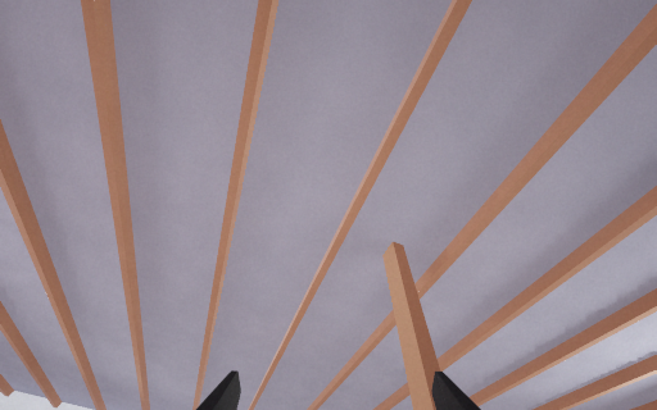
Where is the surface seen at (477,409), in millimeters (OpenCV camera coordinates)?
(53, 72, 78)

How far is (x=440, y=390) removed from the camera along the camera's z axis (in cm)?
9.4

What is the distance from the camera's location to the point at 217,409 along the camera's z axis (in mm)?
81

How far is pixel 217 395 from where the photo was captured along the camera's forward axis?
84 mm

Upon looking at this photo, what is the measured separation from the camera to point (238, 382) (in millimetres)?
99

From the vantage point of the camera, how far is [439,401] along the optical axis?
0.095 m

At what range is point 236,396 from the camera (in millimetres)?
98

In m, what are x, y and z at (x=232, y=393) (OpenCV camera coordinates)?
(-0.041, 0.081, 0.094)

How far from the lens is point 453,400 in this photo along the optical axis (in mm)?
84

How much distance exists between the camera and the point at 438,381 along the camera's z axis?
0.316 feet

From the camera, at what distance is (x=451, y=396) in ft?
0.282
